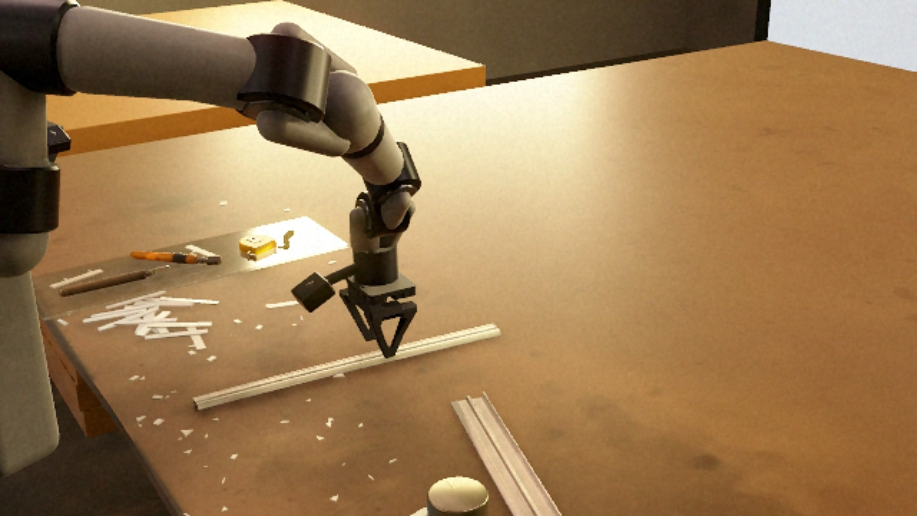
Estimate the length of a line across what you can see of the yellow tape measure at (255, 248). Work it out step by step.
Actual size: about 5.9 cm
Endpoints: (239, 248), (276, 248)
Size in pixels = 276 - 239 = 37 px
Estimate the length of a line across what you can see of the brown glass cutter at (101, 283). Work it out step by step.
Actual size: about 16.7 cm
Endpoints: (58, 293), (168, 268)
Size in pixels = sqrt((168 - 58)^2 + (293 - 268)^2) = 113 px
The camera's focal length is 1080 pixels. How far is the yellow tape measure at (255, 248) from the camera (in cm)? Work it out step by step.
Distance = focal length * actual size / size in pixels = 1080 * 5.9 / 37 = 172.2 cm
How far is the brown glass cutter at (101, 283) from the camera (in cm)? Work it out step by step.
Distance = focal length * actual size / size in pixels = 1080 * 16.7 / 113 = 159.6 cm
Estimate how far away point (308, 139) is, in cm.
103.3
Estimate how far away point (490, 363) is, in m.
1.430
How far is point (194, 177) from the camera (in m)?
2.174
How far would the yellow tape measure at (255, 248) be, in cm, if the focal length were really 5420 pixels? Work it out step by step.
Distance = focal length * actual size / size in pixels = 5420 * 5.9 / 37 = 864.3 cm
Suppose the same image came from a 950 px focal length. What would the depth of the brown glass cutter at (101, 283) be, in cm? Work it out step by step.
Distance = focal length * actual size / size in pixels = 950 * 16.7 / 113 = 140.4 cm
